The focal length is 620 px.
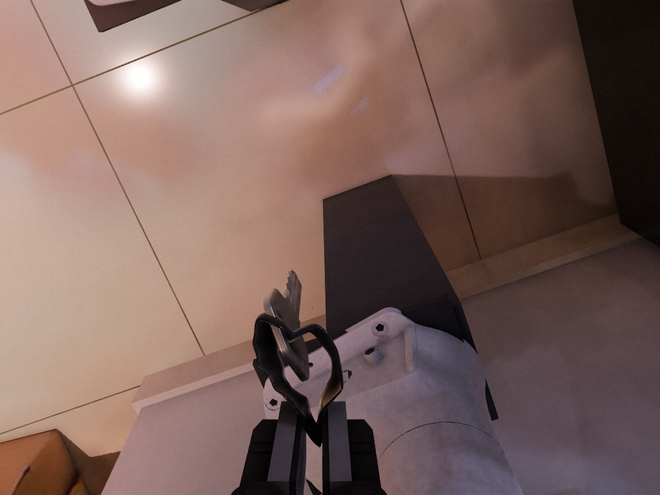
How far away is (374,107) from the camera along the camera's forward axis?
114.5cm

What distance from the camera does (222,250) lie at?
4.028 feet

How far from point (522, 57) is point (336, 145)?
14.58 inches

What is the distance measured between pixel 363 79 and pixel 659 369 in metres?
0.674

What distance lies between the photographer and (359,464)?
153 millimetres

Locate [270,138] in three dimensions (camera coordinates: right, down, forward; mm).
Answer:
(-111, -203, 1160)

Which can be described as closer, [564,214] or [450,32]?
[450,32]

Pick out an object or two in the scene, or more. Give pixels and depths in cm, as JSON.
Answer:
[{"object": "silver key", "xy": [271, 330], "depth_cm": 16.9}]

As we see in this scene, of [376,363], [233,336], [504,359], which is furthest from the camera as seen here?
[233,336]

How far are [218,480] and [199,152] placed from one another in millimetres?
586

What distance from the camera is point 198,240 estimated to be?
1.221 metres

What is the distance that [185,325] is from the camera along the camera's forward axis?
127.9cm

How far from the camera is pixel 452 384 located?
1.746ft

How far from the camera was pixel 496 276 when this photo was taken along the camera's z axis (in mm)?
1152

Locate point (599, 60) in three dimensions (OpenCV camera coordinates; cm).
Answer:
(44.1, -30.5, 101.6)

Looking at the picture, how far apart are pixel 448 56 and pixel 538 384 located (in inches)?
23.65

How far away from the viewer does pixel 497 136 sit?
116.6cm

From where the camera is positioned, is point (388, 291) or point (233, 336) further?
point (233, 336)
